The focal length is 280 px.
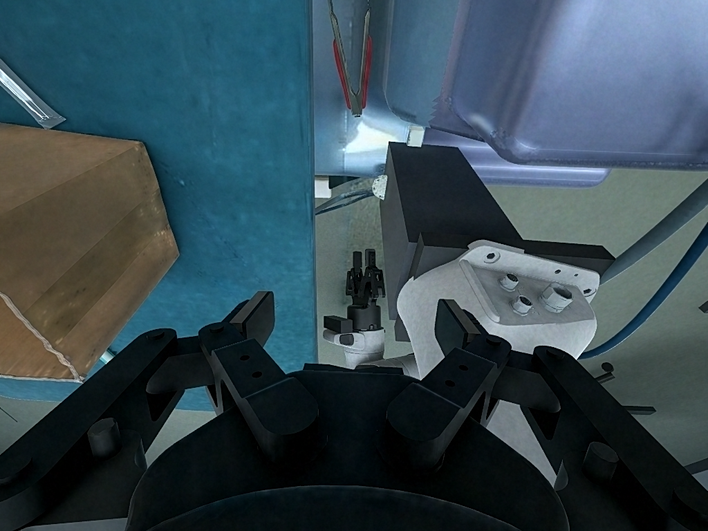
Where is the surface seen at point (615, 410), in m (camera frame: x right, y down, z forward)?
(0.068, 0.037, 0.074)

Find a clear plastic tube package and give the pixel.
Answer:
(53,118)

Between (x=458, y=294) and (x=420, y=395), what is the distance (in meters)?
0.226

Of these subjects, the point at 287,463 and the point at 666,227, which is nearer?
the point at 287,463

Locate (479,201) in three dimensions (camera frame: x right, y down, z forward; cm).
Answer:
(17.8, -9.1, 40.3)

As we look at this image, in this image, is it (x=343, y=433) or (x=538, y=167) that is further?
(x=538, y=167)

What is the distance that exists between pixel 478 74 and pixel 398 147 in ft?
0.919

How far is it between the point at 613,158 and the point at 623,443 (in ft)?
0.812

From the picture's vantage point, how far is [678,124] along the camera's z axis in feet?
0.666

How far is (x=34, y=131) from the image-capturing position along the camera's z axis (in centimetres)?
23.5

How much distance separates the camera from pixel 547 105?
19.8 centimetres

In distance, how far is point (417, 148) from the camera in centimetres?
55.0

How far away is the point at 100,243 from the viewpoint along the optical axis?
21.5cm

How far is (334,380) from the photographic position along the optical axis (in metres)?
0.082

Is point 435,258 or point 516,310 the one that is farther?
point 435,258

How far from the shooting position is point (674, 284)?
0.806 feet

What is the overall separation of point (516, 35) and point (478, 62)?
0.069m

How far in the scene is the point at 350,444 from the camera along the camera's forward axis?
0.203ft
